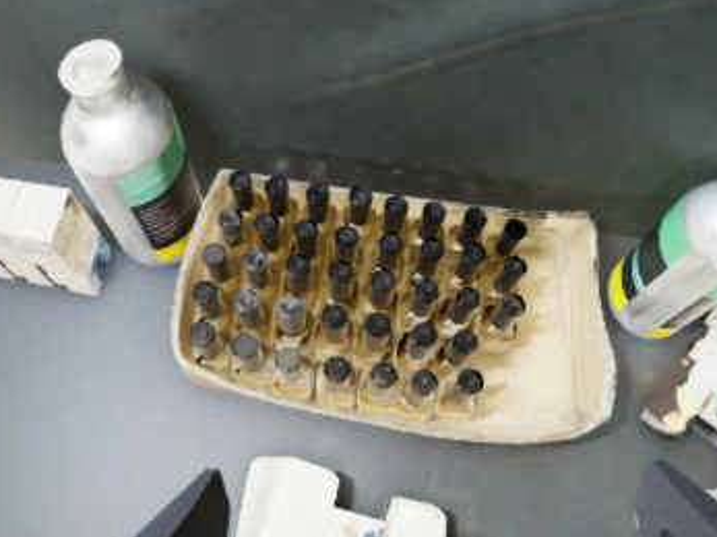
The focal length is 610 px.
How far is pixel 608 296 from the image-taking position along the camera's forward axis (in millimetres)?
436

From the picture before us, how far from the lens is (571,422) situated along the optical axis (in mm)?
400

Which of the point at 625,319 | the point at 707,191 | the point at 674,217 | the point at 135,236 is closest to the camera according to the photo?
the point at 707,191

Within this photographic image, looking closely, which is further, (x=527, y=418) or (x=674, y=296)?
(x=527, y=418)

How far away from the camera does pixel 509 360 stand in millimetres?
417

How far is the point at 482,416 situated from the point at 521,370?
0.044 metres

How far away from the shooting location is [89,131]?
0.304 m

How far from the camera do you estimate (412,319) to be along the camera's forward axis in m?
0.391

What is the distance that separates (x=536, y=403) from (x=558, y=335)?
0.055 metres

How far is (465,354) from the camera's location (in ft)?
1.154

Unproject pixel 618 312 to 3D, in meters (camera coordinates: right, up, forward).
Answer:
(0.192, -0.035, 0.424)

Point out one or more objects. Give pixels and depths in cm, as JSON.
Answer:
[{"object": "silver aluminium bottle", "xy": [709, 217], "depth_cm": 30.9}]

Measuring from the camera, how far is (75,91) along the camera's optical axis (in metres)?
0.277

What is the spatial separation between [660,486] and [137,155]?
11.67 inches

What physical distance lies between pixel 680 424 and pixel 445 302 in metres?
0.192

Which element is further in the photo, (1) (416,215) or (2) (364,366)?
(1) (416,215)

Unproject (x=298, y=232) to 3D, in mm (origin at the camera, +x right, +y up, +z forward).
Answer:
(-37, 22, 378)

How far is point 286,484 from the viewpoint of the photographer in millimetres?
354
